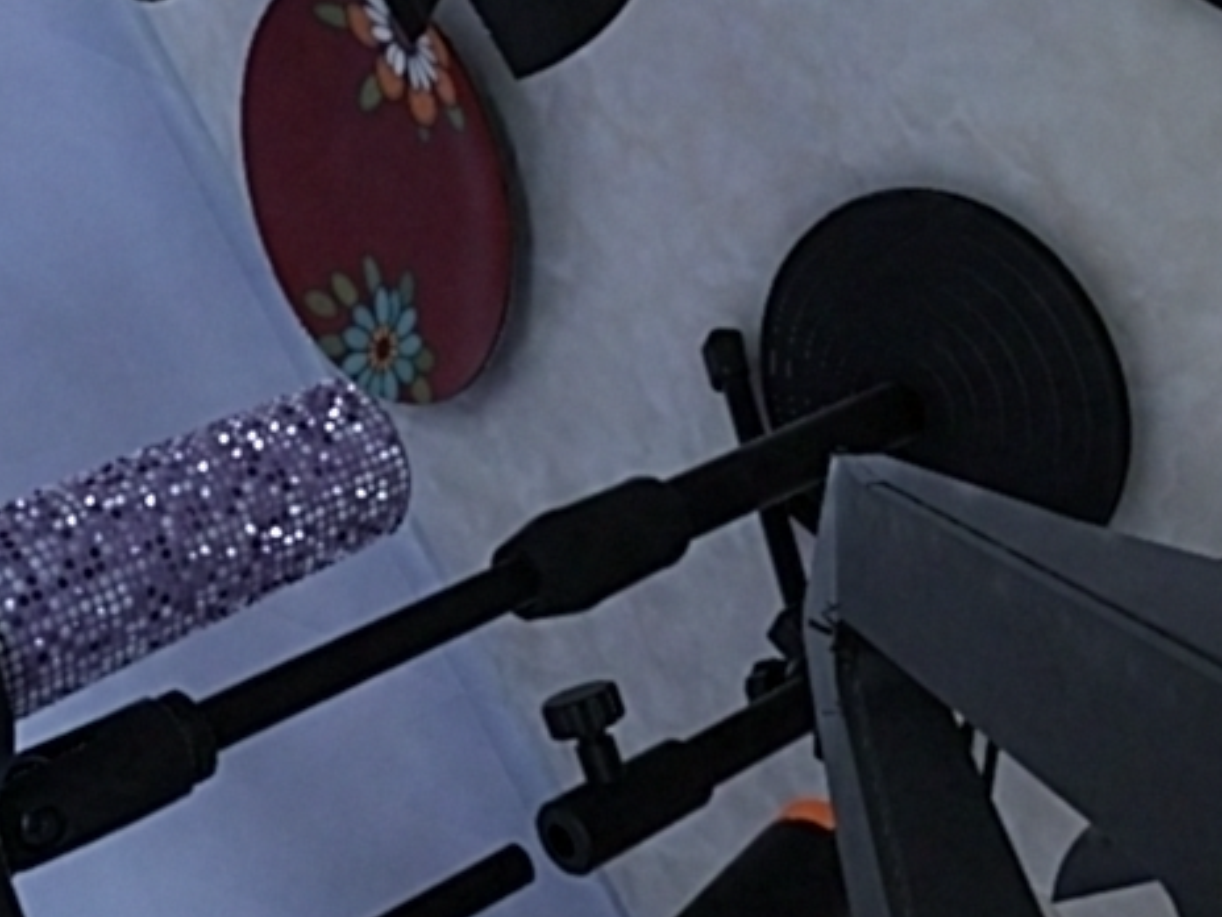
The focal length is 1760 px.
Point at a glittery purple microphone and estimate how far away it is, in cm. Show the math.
Pixel: (56, 581)
Endpoints: (143, 448), (226, 616)
Apparent span = sqrt((226 - 143)**2 + (616 - 448)**2) = 187 px
Real span ~ 3.5 cm
Distance from the camera = focal length * real span / apparent span = 1760 * 3.5 / 187 = 32.9 cm
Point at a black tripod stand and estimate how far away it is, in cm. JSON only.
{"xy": [657, 786], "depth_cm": 40.2}
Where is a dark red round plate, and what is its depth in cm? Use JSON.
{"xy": [420, 306], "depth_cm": 64.7}
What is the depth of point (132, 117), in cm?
78.0
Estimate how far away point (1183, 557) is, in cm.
8.9
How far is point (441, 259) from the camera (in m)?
0.629
